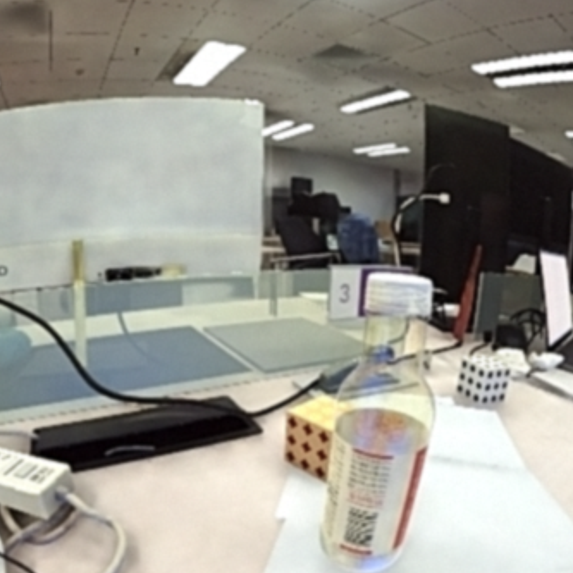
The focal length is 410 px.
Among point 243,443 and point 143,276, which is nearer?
point 243,443

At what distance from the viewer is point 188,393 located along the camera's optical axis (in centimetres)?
54.7

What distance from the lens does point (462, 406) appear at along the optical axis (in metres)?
0.519

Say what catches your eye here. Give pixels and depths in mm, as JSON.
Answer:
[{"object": "paper sheet", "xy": [468, 431], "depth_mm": 448}, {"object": "plastic bottle", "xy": [367, 491], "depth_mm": 217}]

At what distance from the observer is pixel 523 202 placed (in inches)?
44.90

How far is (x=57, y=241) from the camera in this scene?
1.984ft

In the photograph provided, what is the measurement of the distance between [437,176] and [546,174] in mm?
548

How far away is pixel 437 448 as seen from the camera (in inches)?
16.05

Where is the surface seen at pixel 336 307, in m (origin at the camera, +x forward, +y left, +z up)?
(0.643, -0.079, -0.032)

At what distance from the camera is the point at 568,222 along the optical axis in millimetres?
1278

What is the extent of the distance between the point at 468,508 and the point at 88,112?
2.453ft

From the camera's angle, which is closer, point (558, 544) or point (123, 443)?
point (558, 544)

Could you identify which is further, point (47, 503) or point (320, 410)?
point (320, 410)

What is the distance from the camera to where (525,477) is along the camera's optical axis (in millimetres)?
347

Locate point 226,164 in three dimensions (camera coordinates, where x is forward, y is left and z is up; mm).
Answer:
(674, 98, 210)

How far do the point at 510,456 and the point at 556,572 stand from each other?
0.181 metres

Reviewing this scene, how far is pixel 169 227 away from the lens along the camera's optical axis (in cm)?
66.4

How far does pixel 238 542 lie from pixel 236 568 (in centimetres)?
2.8
